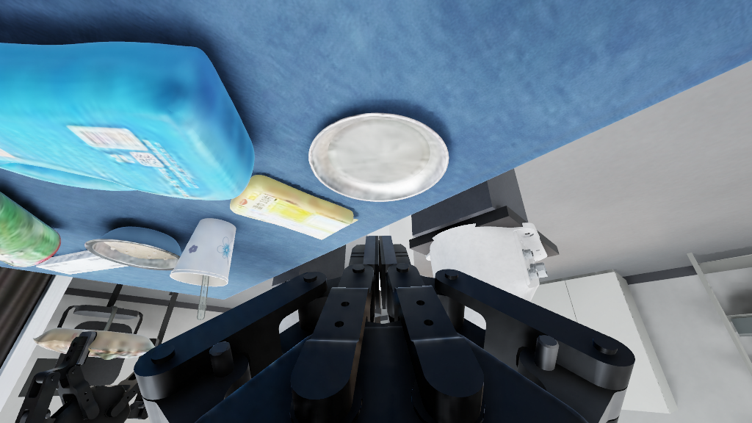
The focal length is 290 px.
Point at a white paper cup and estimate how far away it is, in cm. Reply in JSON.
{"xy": [202, 256], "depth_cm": 39.5}
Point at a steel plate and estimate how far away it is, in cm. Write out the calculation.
Position in the image: (340, 150)
Opposite edges: (308, 157), (448, 157)
Size in the image = 448 - 308 = 140 px
Real size ≈ 13.7 cm
Depth = focal length * real size / size in the image = 290 * 13.7 / 140 = 28.4 cm
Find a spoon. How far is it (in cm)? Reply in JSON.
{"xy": [205, 291], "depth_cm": 43.1}
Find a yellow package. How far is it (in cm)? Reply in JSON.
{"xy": [317, 216], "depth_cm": 37.3}
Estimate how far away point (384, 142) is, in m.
0.28
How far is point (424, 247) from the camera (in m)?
0.48
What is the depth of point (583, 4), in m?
0.17
